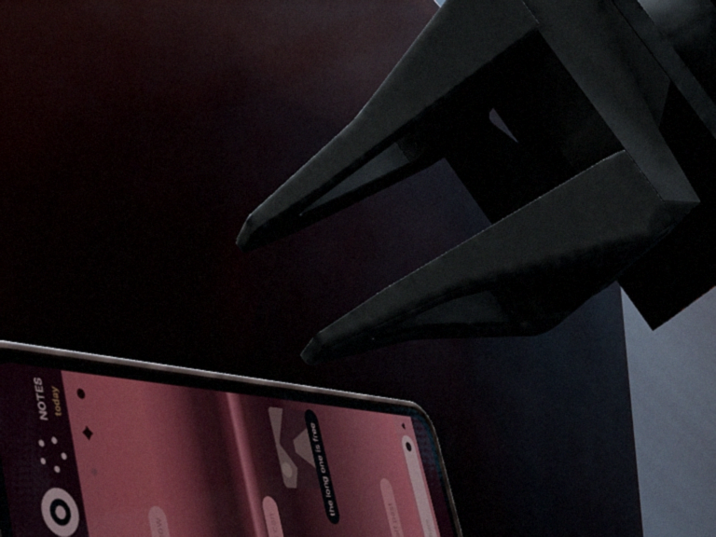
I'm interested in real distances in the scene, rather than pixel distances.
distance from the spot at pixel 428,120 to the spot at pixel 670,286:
7.5 centimetres
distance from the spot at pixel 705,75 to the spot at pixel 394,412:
11.7 centimetres
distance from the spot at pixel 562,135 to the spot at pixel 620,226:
3.2 centimetres
